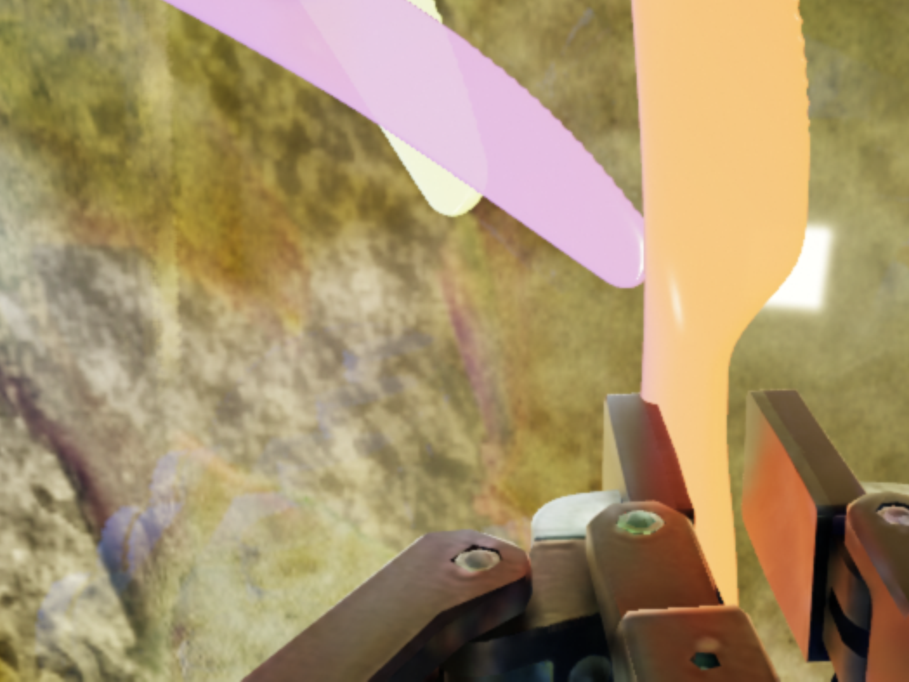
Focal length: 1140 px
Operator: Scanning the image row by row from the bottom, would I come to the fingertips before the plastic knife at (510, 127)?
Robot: yes
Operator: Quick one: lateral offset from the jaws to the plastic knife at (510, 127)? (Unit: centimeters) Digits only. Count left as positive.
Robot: 2.6
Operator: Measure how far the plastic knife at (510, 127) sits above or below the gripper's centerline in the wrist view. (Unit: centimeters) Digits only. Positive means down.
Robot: -4.0
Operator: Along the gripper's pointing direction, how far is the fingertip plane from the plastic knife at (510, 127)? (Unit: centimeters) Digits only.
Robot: 4.8
